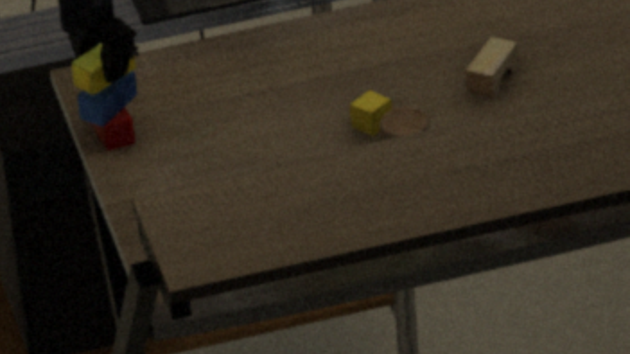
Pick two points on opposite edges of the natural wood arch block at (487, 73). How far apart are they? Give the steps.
True size: about 6.8 cm
Endpoints: (473, 93), (511, 41)
Size in the image = sqrt((511 - 473)^2 + (93 - 41)^2) = 64 px
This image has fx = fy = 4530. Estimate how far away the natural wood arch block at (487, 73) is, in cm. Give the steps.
Depth = focal length * true size / size in the image = 4530 * 6.8 / 64 = 481.3 cm
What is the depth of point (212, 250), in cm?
416.5
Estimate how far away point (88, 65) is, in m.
4.47
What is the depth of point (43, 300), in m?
5.06
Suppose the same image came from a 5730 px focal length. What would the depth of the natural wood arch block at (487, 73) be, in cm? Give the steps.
Depth = focal length * true size / size in the image = 5730 * 6.8 / 64 = 608.8 cm
